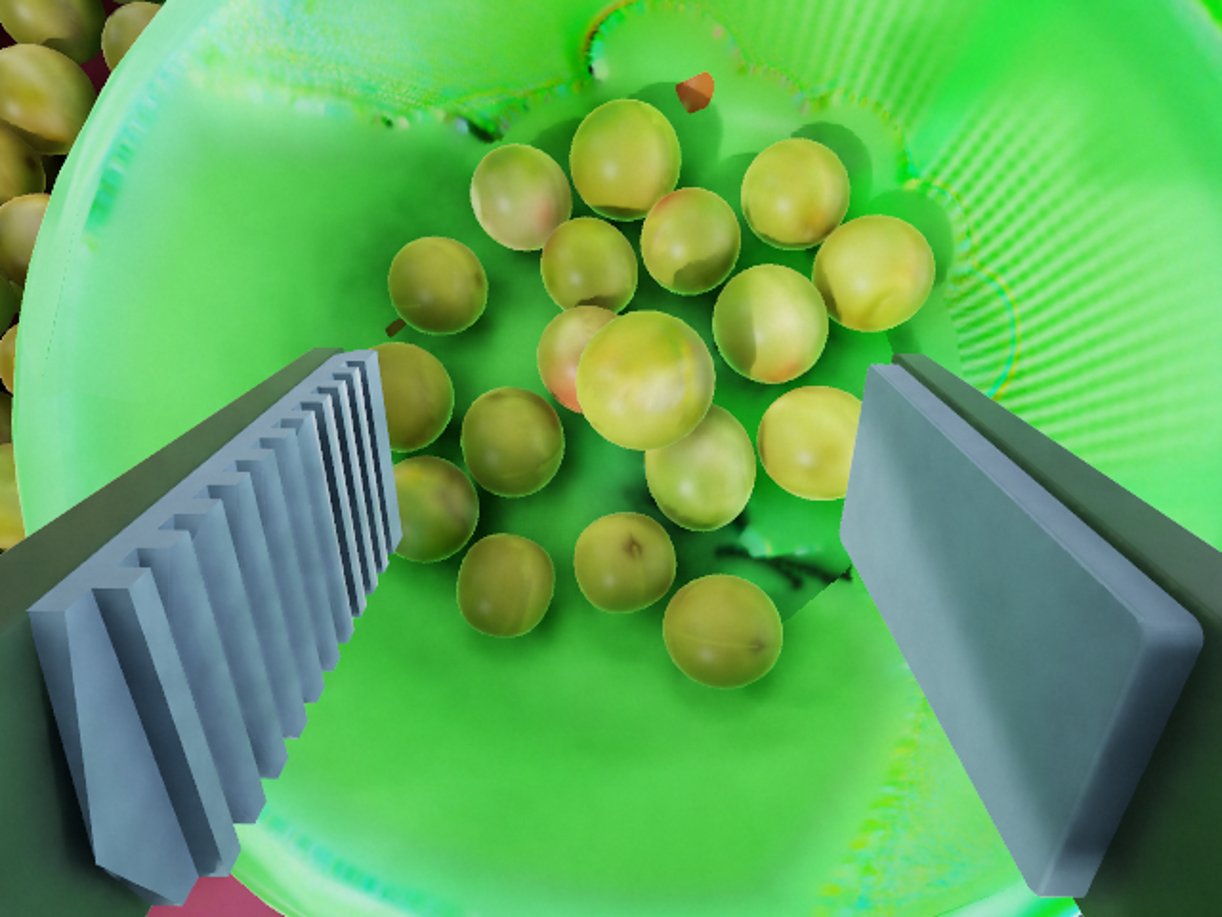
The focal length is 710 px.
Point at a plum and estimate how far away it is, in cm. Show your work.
Pixel: (741, 627)
Opposite edges: (663, 632), (782, 632)
Size in pixels = 782 − 663 = 119 px
Physical size ≈ 3.2 cm
Depth = focal length × physical size / size in pixels = 710 × 3.2 / 119 = 19.1 cm
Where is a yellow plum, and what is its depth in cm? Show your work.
Pixel: (858, 272)
Opposite edges: (850, 219), (899, 324)
Size in pixels = √((899 − 850)² + (324 − 219)²) = 116 px
Physical size ≈ 3.5 cm
Depth = focal length × physical size / size in pixels = 710 × 3.5 / 116 = 21.4 cm
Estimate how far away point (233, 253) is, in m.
0.196
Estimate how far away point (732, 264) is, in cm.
22.1
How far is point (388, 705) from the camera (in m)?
0.181
